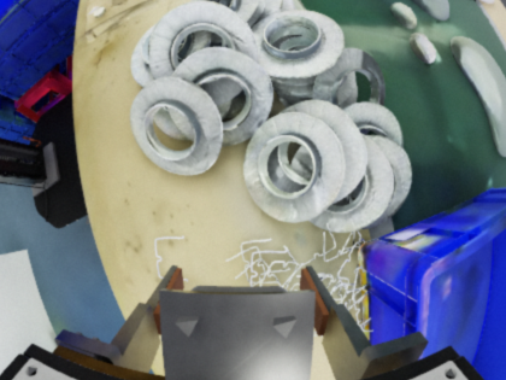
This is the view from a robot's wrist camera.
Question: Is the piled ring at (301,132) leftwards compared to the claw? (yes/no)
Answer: no

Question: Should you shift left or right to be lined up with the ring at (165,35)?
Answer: left

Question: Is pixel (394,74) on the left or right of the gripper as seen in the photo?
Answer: right

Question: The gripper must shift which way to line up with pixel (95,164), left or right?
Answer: left

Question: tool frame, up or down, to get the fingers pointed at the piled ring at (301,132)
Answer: up

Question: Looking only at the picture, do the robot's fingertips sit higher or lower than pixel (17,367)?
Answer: higher

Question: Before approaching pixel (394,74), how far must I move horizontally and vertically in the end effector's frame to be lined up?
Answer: right: 25.6 centimetres, then up: 22.1 centimetres

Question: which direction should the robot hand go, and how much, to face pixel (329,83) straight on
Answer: right: 10.3 centimetres, then up: 16.1 centimetres

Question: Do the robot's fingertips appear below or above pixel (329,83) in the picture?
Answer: below

